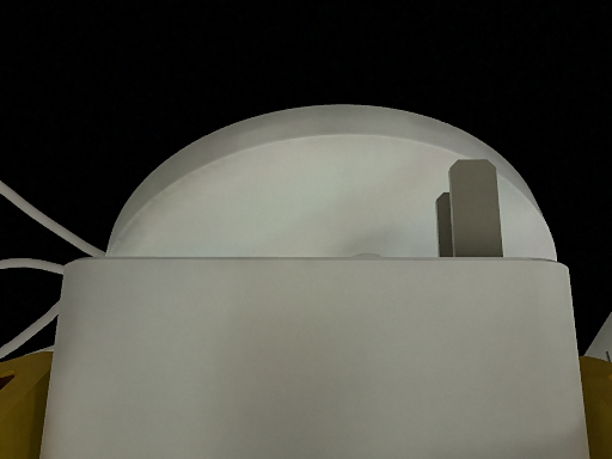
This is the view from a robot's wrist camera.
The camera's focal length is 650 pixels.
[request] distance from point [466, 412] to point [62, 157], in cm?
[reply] Around 15.1cm.
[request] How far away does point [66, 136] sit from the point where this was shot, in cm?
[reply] It's 18.3cm away.
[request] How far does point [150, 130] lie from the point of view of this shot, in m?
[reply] Roughly 0.184m from the viewpoint.
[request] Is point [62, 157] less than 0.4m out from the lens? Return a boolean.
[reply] True
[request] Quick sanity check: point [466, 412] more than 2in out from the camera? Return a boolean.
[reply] True
